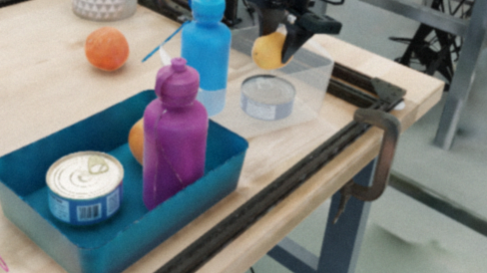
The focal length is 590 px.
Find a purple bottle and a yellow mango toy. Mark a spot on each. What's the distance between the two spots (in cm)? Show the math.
Purple bottle: at (167, 165), depth: about 65.6 cm
Yellow mango toy: at (261, 56), depth: about 90.4 cm
Offset in the image plane: about 16.4 cm
Depth offset = 90.4 - 65.6 = 24.8 cm
Straight-line distance = sqrt(offset in the image plane^2 + depth offset^2) = sqrt(16.4^2 + 24.8^2) = 29.7 cm
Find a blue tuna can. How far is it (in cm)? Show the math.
Pixel: (92, 191)
Opposite edges: (47, 189), (122, 189)
Apparent size = 122 - 47 = 75 px
Real size: about 8.2 cm
Depth = focal length * real size / apparent size = 590 * 8.2 / 75 = 64.5 cm
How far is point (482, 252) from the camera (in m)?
1.865
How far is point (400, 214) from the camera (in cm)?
198.5
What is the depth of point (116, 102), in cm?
91.2
